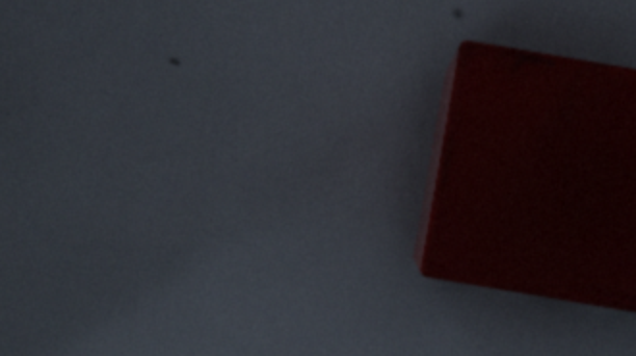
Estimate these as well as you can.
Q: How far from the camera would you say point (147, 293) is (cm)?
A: Maybe 25.7 centimetres.
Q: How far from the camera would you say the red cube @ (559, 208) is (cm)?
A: Roughly 20.2 centimetres.
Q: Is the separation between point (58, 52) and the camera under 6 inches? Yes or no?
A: no
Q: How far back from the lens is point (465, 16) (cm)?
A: 25.4 centimetres.
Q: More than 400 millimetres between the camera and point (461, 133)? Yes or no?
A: no
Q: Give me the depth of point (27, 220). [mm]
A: Around 259 millimetres.
